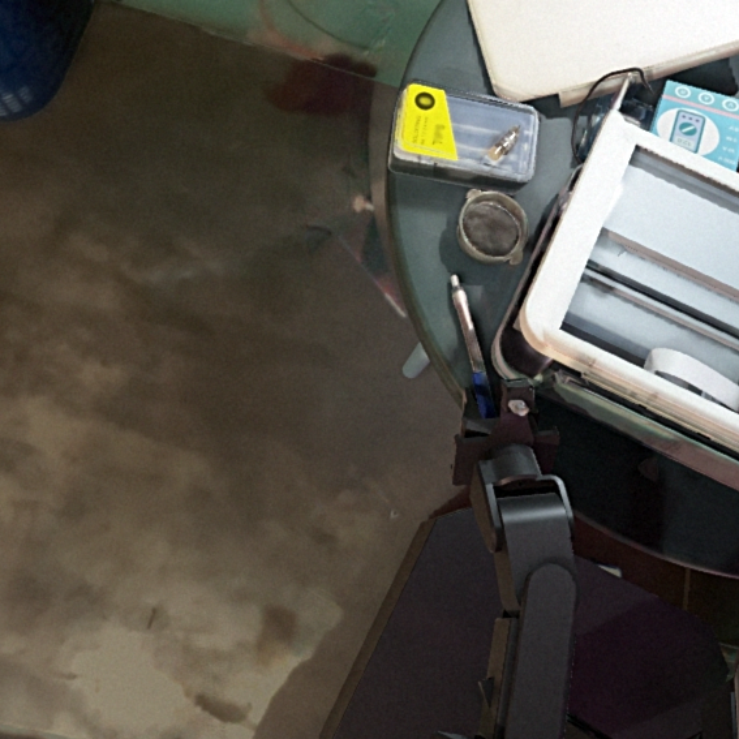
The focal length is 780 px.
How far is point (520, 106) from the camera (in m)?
0.881
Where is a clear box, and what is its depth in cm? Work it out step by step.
Position in the image: (442, 136)
Edge pixels: (392, 122), (537, 150)
Size in the image = √((537 − 392)² + (150 − 122)²) = 148 px
True size ≈ 17.1 cm
Depth = focal length × true size / size in the image = 780 × 17.1 / 148 = 90.1 cm
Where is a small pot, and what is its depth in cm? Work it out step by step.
Position in the image: (510, 203)
Edge pixels: (489, 265), (497, 192)
Size in the image = √((497 − 489)² + (265 − 192)²) = 73 px
True size ≈ 8.4 cm
Depth = focal length × true size / size in the image = 780 × 8.4 / 73 = 89.8 cm
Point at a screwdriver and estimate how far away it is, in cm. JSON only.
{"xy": [481, 374], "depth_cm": 84.3}
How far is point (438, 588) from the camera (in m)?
1.451
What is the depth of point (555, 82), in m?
0.914
